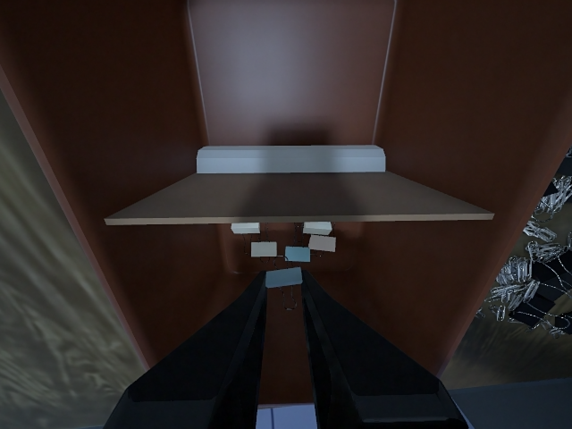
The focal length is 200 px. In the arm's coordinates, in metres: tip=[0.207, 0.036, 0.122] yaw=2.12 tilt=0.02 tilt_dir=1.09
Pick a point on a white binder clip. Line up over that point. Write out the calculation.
White binder clip: at (263, 249)
Where the gripper would land: (283, 234)
Error right in the picture ≈ -0.016 m
Error up in the picture ≈ -0.011 m
Picture right, in the arm's axes = (cos(yaw), sin(yaw)) = (cos(2.12), sin(2.12)) = (-0.522, 0.853)
Picture up, in the arm's axes = (-sin(yaw), cos(yaw)) = (-0.853, -0.522)
Move = error right * picture right + error up * picture up = -0.016 * (-0.522, 0.853) + (-0.011) * (-0.853, -0.522) = (0.018, -0.008) m
Target = tip + move = (0.207, 0.036) + (0.018, -0.008) = (0.225, 0.028) m
Length of the move = sqrt(0.018^2 + (-0.008)^2) = 0.01970 m
Lined up to begin with (within 0.02 m)? 0.01970 < 0.02, so yes
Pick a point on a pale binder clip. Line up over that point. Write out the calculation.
Pale binder clip: at (320, 240)
Where the gripper would land: (283, 234)
Error right in the picture ≈ 0.029 m
Error up in the picture ≈ -0.005 m
Picture right, in the arm's axes = (cos(yaw), sin(yaw)) = (cos(2.12), sin(2.12)) = (-0.522, 0.853)
Picture up, in the arm's axes = (-sin(yaw), cos(yaw)) = (-0.853, -0.522)
Move = error right * picture right + error up * picture up = 0.029 * (-0.522, 0.853) + (-0.005) * (-0.853, -0.522) = (-0.011, 0.027) m
Target = tip + move = (0.207, 0.036) + (-0.011, 0.027) = (0.196, 0.063) m
Length of the move = sqrt((-0.011)^2 + 0.027^2) = 0.029 m
Lined up to begin with (within 0.02 m)? 0.029 >= 0.02, so no
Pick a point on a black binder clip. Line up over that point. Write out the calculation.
Black binder clip: at (525, 310)
Where the gripper would land: (283, 234)
Error right in the picture ≈ 0.238 m
Error up in the picture ≈ -0.092 m
Picture right, in the arm's axes = (cos(yaw), sin(yaw)) = (cos(2.12), sin(2.12)) = (-0.522, 0.853)
Picture up, in the arm's axes = (-sin(yaw), cos(yaw)) = (-0.853, -0.522)
Move = error right * picture right + error up * picture up = 0.238 * (-0.522, 0.853) + (-0.092) * (-0.853, -0.522) = (-0.046, 0.251) m
Target = tip + move = (0.207, 0.036) + (-0.046, 0.251) = (0.161, 0.287) m
Length of the move = sqrt((-0.046)^2 + 0.251^2) = 0.255 m
Lined up to begin with (within 0.02 m)? 0.255 >= 0.02, so no
